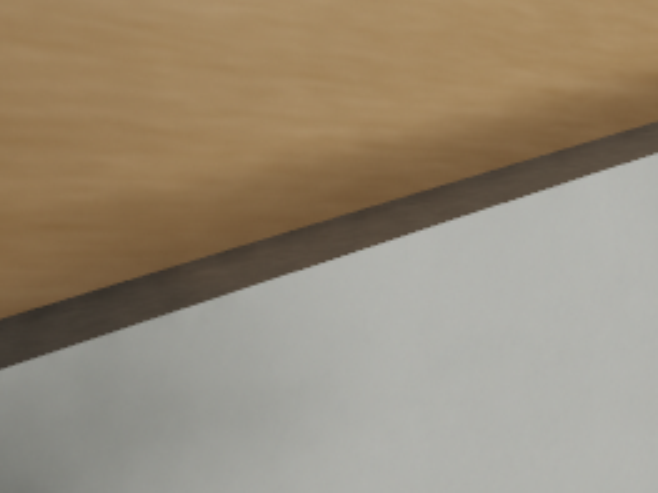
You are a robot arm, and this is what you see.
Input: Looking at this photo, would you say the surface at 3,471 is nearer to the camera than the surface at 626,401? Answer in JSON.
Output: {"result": true}
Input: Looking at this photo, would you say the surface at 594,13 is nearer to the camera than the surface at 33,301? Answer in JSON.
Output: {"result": false}
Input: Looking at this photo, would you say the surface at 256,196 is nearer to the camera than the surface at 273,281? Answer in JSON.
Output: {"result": false}
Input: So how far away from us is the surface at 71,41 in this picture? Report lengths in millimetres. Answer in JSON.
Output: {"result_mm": 175}
